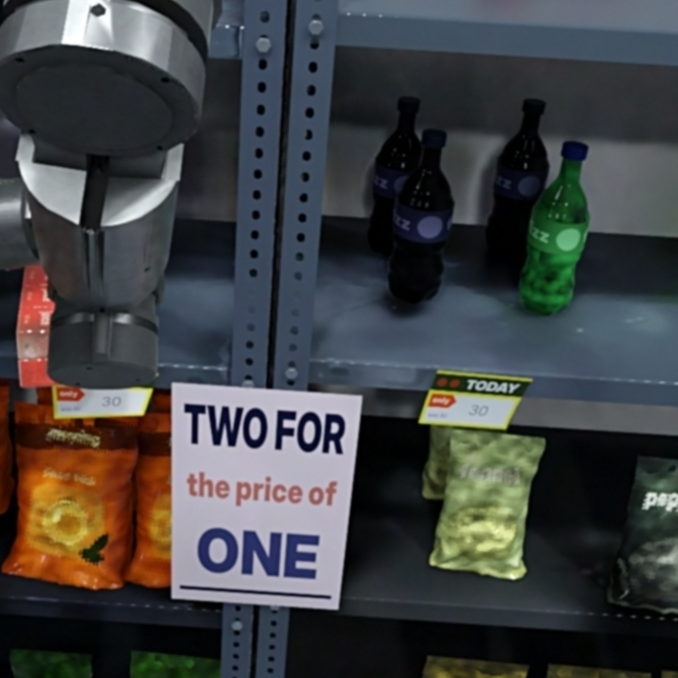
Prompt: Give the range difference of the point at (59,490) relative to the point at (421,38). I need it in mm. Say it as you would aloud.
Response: Three hundred eighty-two millimetres.

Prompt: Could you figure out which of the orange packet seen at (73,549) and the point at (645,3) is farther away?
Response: The orange packet seen at (73,549).

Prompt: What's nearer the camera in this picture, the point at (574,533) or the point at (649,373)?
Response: The point at (649,373).

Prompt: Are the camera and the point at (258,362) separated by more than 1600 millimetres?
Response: Nope.

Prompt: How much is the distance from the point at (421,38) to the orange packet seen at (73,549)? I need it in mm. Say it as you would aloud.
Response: Seven hundred ninety-nine millimetres.

